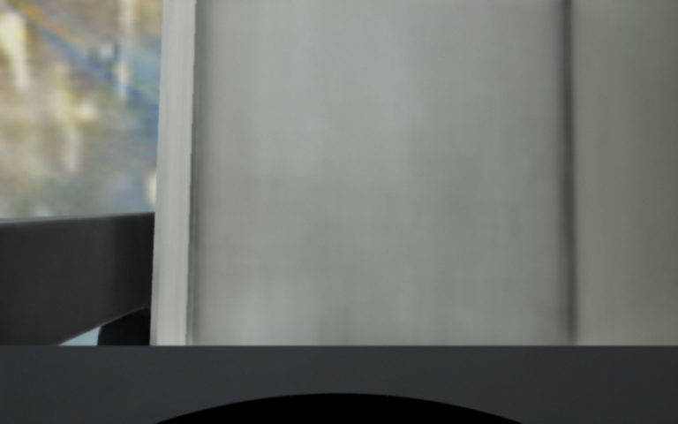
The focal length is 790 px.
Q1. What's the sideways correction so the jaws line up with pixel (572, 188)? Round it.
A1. That's 2 cm to the right.

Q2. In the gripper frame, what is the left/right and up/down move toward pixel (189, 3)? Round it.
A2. 3 cm to the left and 3 cm up should do it.

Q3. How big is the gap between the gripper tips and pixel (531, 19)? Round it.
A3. It's 4 cm.

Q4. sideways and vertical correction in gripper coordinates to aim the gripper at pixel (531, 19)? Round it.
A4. The alignment correction needed for pixel (531, 19) in the tool frame is 1 cm to the right and 3 cm up.

